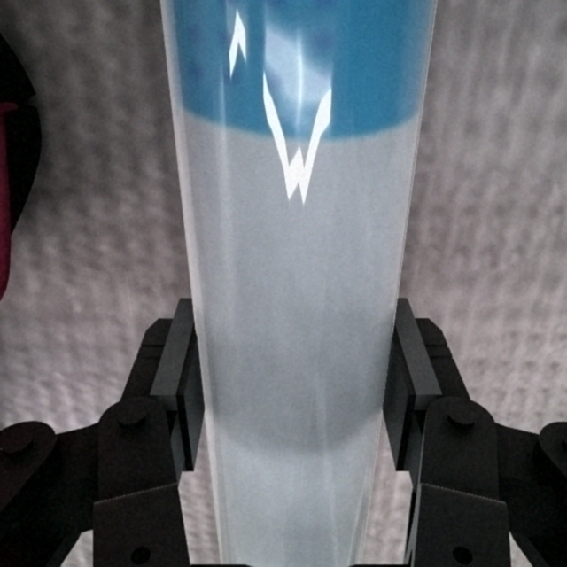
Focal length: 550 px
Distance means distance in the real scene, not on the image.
Operator: Could you work out the distance between the point at (491, 457) and the point at (549, 491)?
Robot: Looks like 1.2 cm.
Operator: Next, the distance between the point at (434, 521) and the point at (45, 229).
Robot: Looks like 12.1 cm.
Operator: Camera-to-point at (549, 491) range?
Robot: Estimated at 9.2 cm.
Operator: How far is the point at (29, 180) from me, looking through this camera?
Robot: The camera is 13.5 cm from the point at (29, 180).
Operator: The point at (508, 79) and the point at (491, 457): which one is nearer to the camera?
Robot: The point at (491, 457) is the nearer one.
Operator: I want to know how far the point at (434, 521) is from the camera.
Robot: About 7.5 cm from the camera.
Operator: The point at (94, 343) is less than 30 cm from camera, true? Write 1 for yes and 0 for no.
Robot: 1
Operator: Need depth of the point at (45, 229) from the camera.
Robot: It's 14.7 cm away.
